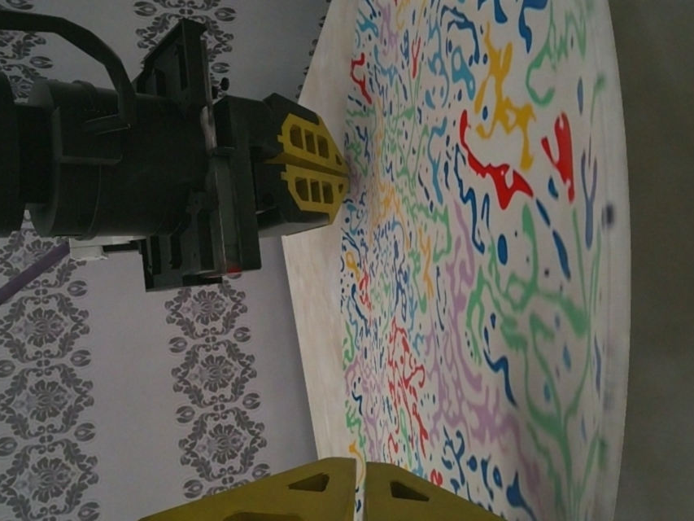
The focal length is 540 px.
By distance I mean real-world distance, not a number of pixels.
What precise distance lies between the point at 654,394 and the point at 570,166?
7.2 centimetres

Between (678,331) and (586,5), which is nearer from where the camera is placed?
(586,5)

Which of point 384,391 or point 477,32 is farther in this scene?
point 384,391

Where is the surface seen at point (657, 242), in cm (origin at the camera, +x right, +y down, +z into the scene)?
(6.8, -0.4, 11.7)

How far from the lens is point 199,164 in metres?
0.206

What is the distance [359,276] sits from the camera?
288mm

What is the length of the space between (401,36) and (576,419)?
160mm

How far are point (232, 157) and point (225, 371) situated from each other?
1.012 feet

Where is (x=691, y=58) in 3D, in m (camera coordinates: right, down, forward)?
(0.069, -0.040, 0.106)

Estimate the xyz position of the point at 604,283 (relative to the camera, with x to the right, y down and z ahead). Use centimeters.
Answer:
(2.9, 0.3, 6.1)

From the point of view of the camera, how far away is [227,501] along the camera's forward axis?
71mm

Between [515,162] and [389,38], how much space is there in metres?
0.135

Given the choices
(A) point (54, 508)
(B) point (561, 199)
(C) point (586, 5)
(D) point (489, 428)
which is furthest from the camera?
(A) point (54, 508)

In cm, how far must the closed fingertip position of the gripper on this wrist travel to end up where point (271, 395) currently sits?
40.3

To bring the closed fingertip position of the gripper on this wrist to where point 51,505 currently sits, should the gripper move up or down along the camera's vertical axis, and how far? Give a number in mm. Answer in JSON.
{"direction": "down", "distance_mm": 148}

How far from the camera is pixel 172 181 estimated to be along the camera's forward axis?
201 mm

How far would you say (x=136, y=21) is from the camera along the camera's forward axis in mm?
391

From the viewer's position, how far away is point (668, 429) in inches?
4.70

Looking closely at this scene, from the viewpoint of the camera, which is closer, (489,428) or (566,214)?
(566,214)

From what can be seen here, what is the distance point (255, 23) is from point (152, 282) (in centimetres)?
25.3

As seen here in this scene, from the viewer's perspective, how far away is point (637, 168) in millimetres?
121

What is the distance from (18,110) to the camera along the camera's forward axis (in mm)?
182

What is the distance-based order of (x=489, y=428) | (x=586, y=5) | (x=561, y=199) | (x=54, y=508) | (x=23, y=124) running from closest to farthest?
(x=586, y=5), (x=561, y=199), (x=489, y=428), (x=23, y=124), (x=54, y=508)

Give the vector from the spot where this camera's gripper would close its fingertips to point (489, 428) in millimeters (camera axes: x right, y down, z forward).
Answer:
(28, -3, 21)

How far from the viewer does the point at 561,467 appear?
0.266 ft

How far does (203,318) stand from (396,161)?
33.3cm

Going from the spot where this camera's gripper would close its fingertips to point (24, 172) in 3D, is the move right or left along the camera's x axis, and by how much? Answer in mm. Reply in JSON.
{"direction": "left", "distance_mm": 109}
